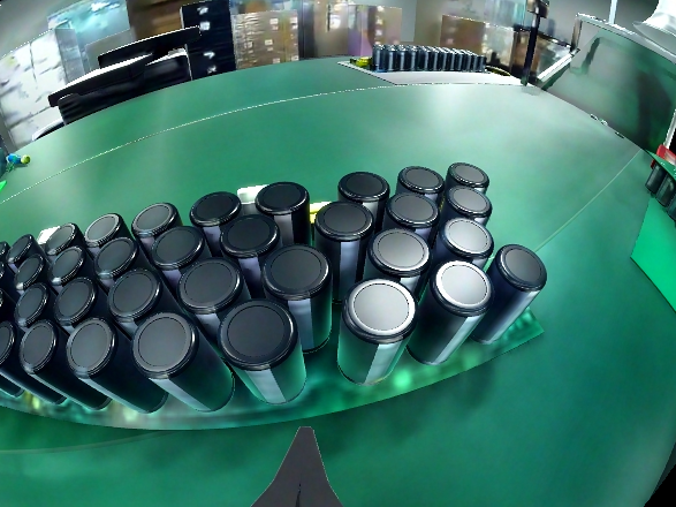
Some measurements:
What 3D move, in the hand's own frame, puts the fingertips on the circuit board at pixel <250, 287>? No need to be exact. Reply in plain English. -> 1 in left, 1 in up and 3 in forward, relative to the hand.
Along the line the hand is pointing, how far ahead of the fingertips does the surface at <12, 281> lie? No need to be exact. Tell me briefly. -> 2 in ahead.
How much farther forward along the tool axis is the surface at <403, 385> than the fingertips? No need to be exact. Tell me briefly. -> 2 in ahead.
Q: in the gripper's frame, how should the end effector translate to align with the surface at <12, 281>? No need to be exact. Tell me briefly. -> Approximately 10 in left and 1 in up.
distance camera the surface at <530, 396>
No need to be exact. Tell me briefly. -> The surface at <530, 396> sits about 5 in away.
